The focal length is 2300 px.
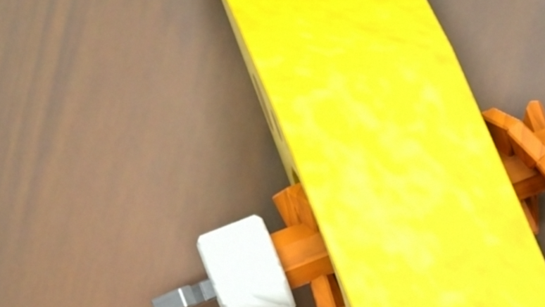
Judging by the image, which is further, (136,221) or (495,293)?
(136,221)

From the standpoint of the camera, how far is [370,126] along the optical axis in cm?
38.6

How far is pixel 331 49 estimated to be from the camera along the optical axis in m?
0.396

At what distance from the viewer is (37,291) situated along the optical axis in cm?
41.7

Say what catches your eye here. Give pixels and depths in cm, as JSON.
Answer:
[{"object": "orange spiral toy", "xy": [249, 299], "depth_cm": 38.9}, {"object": "cheese", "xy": [358, 69], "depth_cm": 39.1}]

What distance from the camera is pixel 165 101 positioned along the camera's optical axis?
0.424m

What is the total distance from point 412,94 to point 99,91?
0.220 feet

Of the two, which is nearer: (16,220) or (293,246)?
(293,246)

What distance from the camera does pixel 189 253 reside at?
418 millimetres

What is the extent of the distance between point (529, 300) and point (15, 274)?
0.328 feet

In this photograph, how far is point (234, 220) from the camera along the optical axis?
0.419 meters

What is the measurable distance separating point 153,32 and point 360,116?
57 mm

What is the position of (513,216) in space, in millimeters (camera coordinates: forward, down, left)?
(377, 10, -40)

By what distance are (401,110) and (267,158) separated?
42mm

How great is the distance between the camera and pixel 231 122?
1.388 ft

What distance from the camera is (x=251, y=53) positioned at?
1.312 feet

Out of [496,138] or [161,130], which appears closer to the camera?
[496,138]

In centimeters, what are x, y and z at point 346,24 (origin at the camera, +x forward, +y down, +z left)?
(40.0, -2.2, -1.3)
